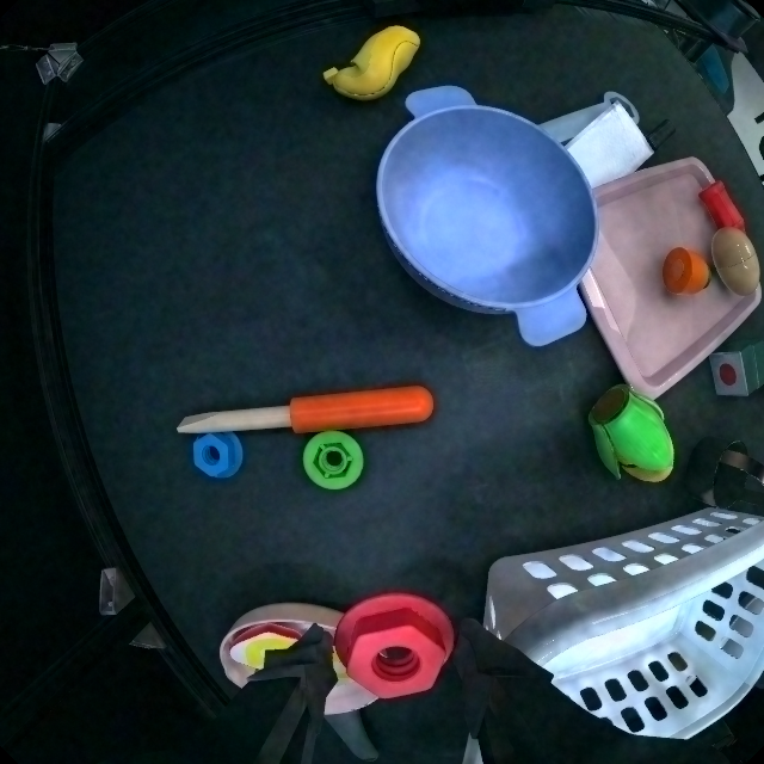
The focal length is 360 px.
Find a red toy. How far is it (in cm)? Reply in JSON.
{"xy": [419, 616], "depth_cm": 8.5}
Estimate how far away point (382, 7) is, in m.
0.181
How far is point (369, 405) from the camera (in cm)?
19.3
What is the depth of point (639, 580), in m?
0.113
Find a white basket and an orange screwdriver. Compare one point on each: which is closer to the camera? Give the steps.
White basket: pixel (603, 596), depth ≈ 11.0 cm
Orange screwdriver: pixel (358, 408), depth ≈ 19.3 cm
Comparison: 11.0 < 19.3
Answer: white basket
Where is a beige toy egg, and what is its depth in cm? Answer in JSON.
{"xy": [722, 250], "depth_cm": 18.5}
